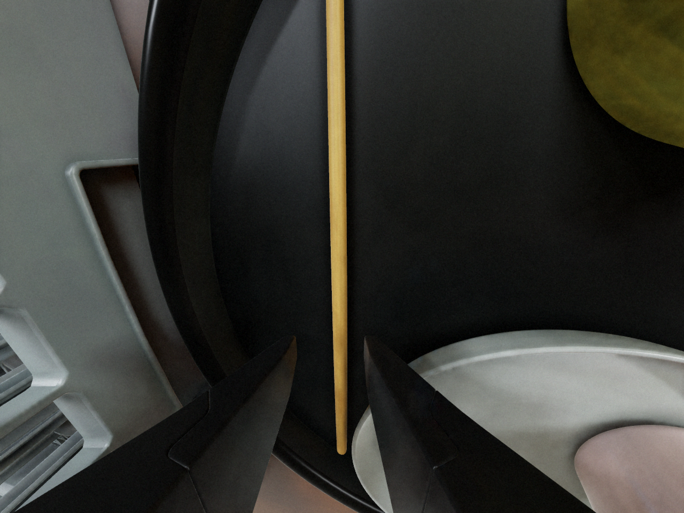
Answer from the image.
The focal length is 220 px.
(1) In this picture, how far from the camera is the wooden chopstick located at 334,107? (Unit: centimeters) Number only.
Solution: 7.5
(2) Please determine whether pixel 579,305 is closer to the camera than pixel 492,412.
Solution: yes
(3) Pixel 350,382 and pixel 631,145: which one is nearer to the camera?
Solution: pixel 631,145
(4) Give me the range from the camera to pixel 554,226. (Unit: centimeters) Number only.
Solution: 8.1
(5) Estimate the camera's range to pixel 576,373. (Unit: centimeters) Number only.
Solution: 9.9
(6) In this photo, does pixel 462,301 lie less than 5 cm from the point the shot was taken from?
Solution: no
(7) Give an estimate of the distance between the wooden chopstick located at 334,107 and pixel 631,145. (Unit: centimeters) Number only.
Solution: 9.2
